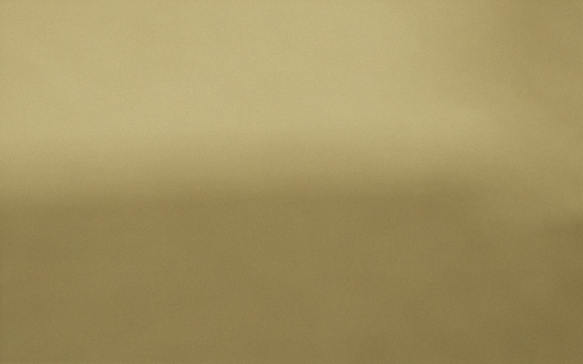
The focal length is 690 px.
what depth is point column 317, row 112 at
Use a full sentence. The photo places point column 317, row 112 at a depth of 58 mm.
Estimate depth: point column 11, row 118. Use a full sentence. The distance from the camera to point column 11, row 118 is 58 mm.
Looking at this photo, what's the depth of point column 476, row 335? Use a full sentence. The distance from the camera to point column 476, row 335 is 50 mm.
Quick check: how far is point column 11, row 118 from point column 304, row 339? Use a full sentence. The segment joining point column 11, row 118 and point column 304, row 339 has a length of 31 mm.
